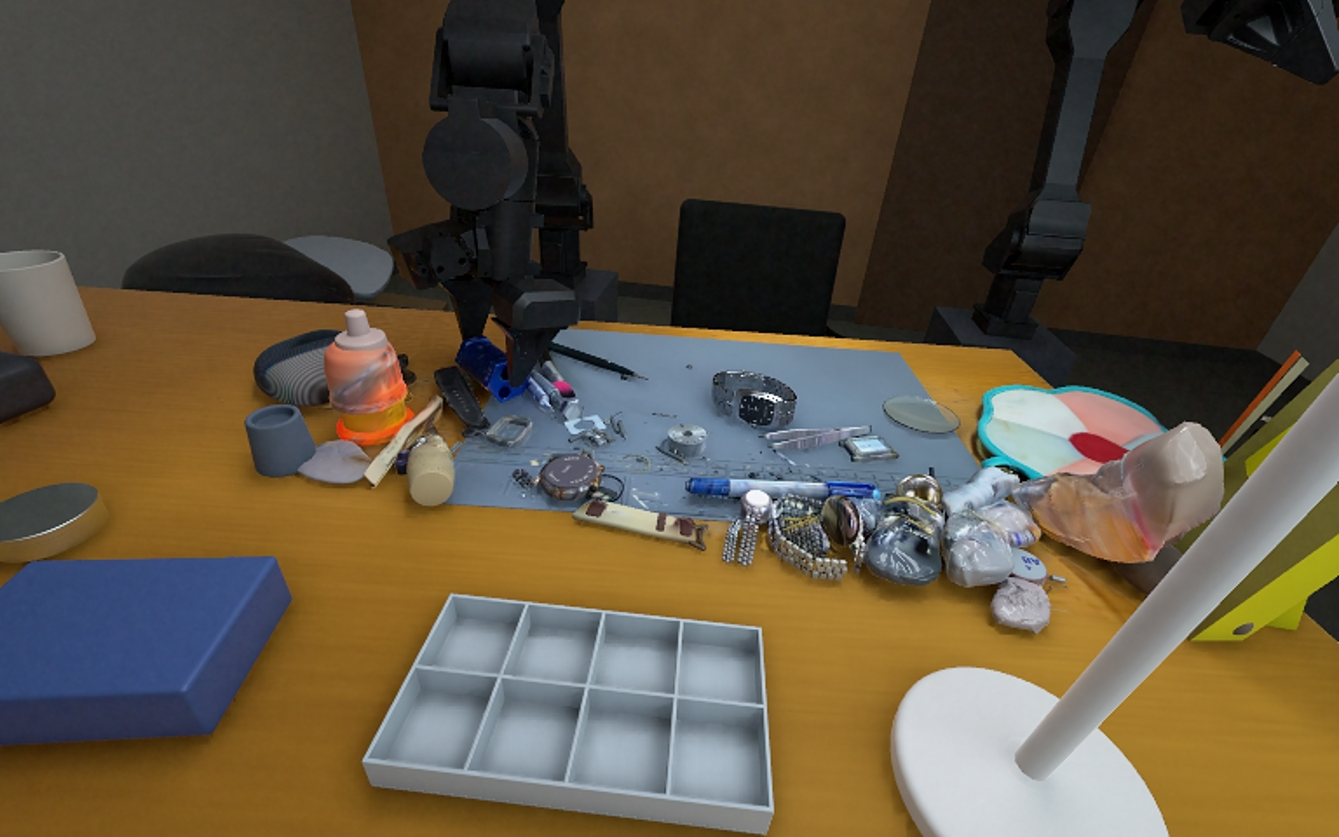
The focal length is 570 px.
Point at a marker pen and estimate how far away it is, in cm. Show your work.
Location: (717, 483)
Endpoints: (685, 487), (880, 493)
Span in pixels = √((880 − 685)² + (493 − 487)²) = 195 px
Physical span ≈ 14.4 cm
Distance from the camera = focal length × physical span / span in pixels = 570 × 14.4 / 195 = 42.1 cm
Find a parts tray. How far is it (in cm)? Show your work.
Location: (529, 712)
Endpoints: (401, 686), (768, 731)
Span in pixels = √((768 − 401)² + (731 − 686)²) = 370 px
Physical span ≈ 17.7 cm
Distance from the camera = focal length × physical span / span in pixels = 570 × 17.7 / 370 = 27.3 cm
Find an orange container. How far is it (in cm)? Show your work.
Location: (372, 419)
Endpoints: (345, 314), (381, 444)
Span in pixels = √((381 − 345)² + (444 − 314)²) = 135 px
Physical span ≈ 10.4 cm
Distance from the camera = focal length × physical span / span in pixels = 570 × 10.4 / 135 = 43.9 cm
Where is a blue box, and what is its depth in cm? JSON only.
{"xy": [182, 653], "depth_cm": 25.6}
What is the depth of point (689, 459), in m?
0.468
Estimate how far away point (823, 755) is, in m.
0.270
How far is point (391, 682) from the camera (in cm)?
28.8
